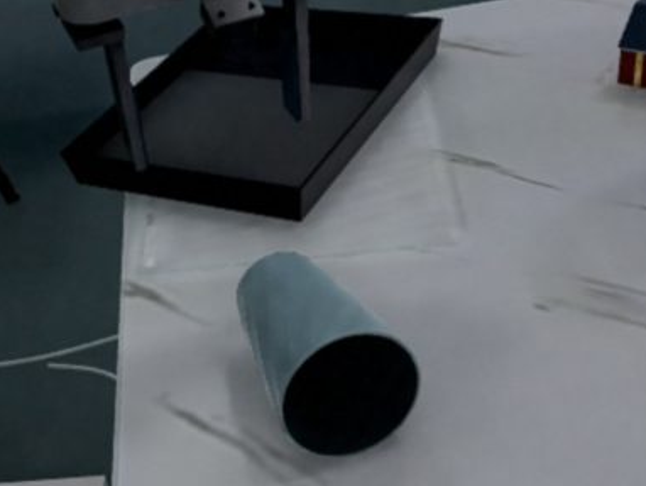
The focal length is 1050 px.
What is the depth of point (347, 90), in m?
0.92
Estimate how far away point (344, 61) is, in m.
0.97
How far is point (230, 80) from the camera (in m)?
0.98
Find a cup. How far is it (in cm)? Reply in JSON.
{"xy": [330, 370], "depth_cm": 66.3}
